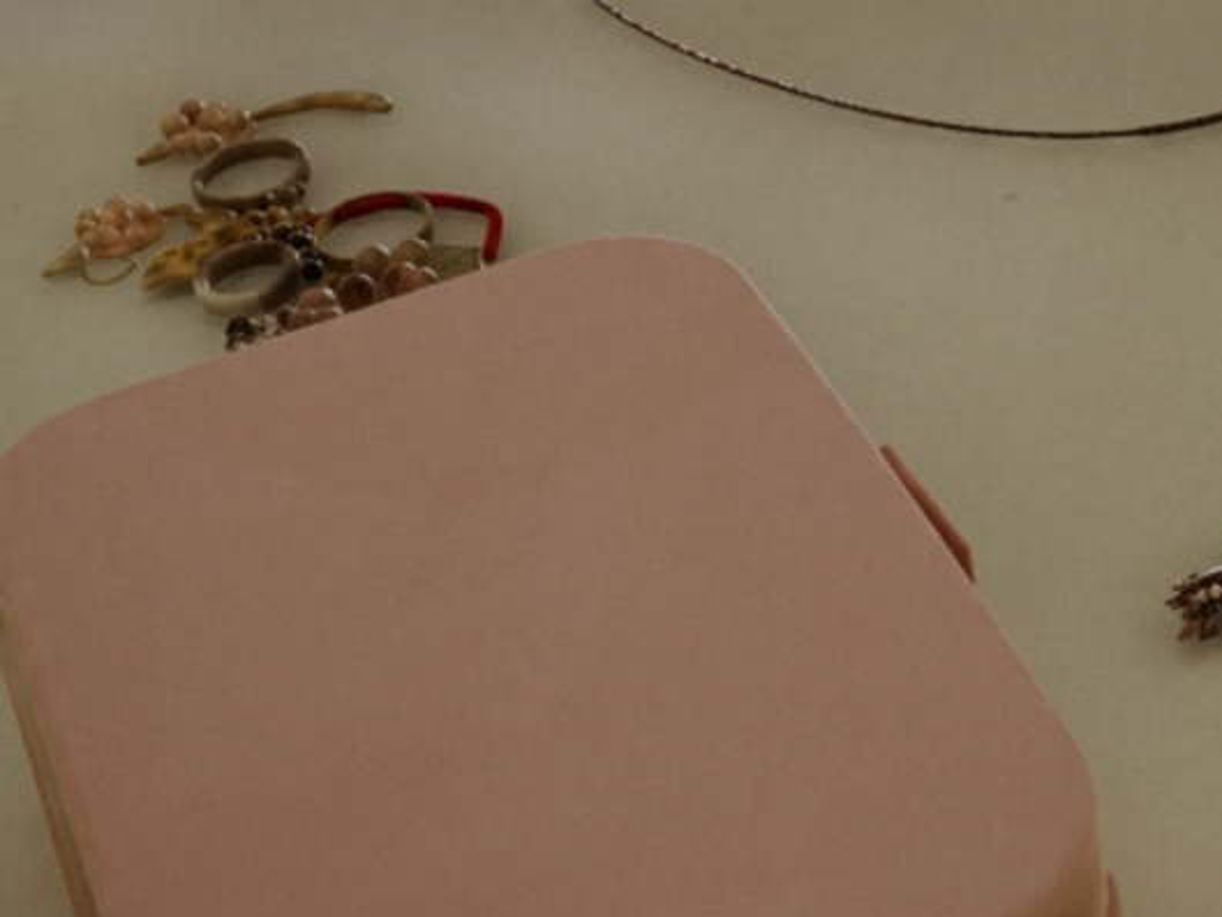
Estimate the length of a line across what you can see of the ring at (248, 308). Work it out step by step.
Physical size ≈ 1.9 cm
Edges: (196, 292), (300, 269)
Apparent size = sqrt((300 - 196)^2 + (292 - 269)^2) = 107 px
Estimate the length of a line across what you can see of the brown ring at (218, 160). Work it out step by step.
Physical size ≈ 2.2 cm
Edges: (194, 194), (308, 159)
Apparent size = sqrt((308 - 194)^2 + (194 - 159)^2) = 119 px
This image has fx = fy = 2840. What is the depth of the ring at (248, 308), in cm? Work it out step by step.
Distance from the camera = focal length * physical size / apparent size = 2840 * 1.9 / 107 = 50.4 cm
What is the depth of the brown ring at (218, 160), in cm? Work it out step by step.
Distance from the camera = focal length * physical size / apparent size = 2840 * 2.2 / 119 = 52.5 cm
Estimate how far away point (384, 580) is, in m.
0.359
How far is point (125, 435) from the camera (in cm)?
39.1
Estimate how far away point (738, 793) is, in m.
0.322
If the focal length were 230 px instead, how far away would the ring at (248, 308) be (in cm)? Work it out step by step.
Distance from the camera = focal length * physical size / apparent size = 230 * 1.9 / 107 = 4.1 cm
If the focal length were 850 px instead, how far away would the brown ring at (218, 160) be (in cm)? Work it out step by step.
Distance from the camera = focal length * physical size / apparent size = 850 * 2.2 / 119 = 15.7 cm
